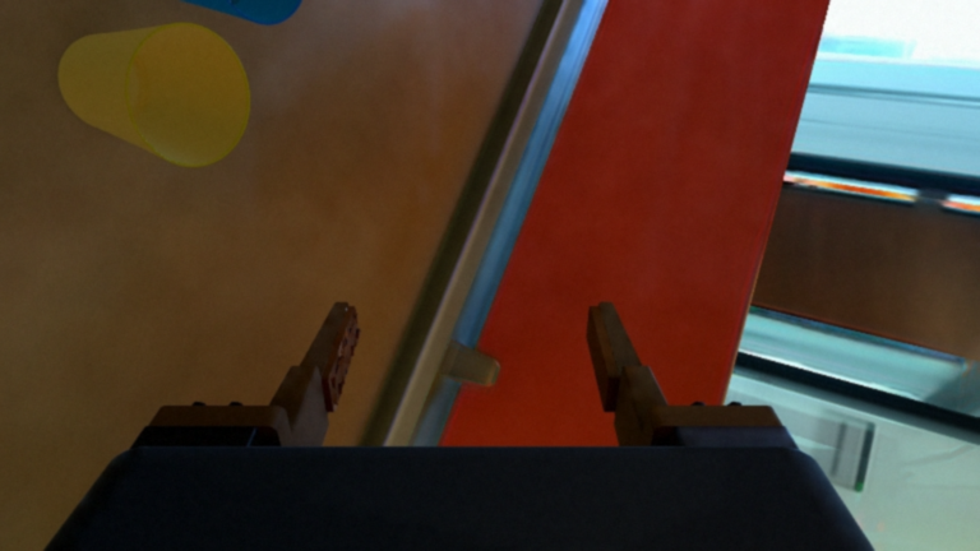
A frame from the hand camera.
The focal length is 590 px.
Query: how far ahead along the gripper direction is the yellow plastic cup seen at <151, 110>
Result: 24.0 centimetres
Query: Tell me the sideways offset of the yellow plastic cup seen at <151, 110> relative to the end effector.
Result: 22.0 centimetres to the left
